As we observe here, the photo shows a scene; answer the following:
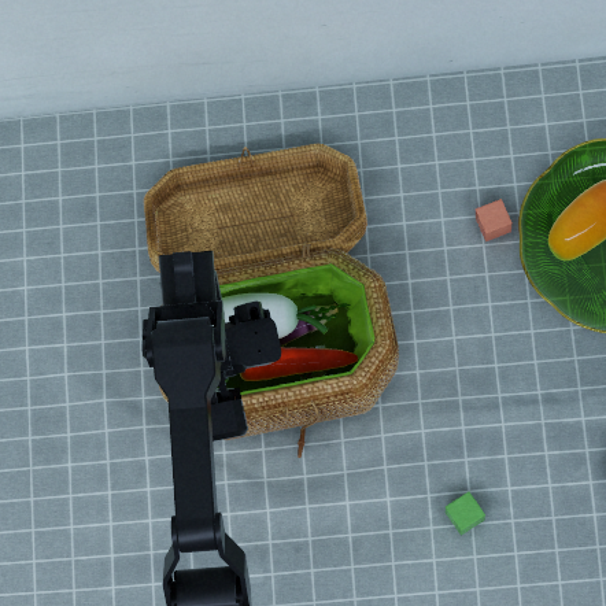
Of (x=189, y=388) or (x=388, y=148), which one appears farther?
(x=388, y=148)

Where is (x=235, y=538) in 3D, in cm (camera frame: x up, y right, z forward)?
(-28.0, -8.1, 234.9)

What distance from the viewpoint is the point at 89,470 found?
7.823 feet

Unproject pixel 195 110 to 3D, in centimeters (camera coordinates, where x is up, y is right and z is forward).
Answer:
(24.4, -13.6, 250.2)

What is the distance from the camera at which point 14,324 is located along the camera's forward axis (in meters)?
2.442

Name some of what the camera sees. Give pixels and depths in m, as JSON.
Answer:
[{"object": "orange mango", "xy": [592, 217], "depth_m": 2.350}]

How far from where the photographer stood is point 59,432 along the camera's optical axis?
7.877 feet

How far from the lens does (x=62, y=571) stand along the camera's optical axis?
2353mm

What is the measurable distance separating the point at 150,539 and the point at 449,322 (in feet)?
1.461

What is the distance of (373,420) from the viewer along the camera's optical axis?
2.376 m

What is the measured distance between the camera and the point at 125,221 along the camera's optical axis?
2.469m

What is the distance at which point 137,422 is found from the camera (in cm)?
239.3

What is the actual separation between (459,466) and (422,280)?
235 mm

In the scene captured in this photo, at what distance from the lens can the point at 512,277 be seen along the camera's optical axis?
95.01 inches

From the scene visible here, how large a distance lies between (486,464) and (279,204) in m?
0.404

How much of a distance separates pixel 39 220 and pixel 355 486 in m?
0.525
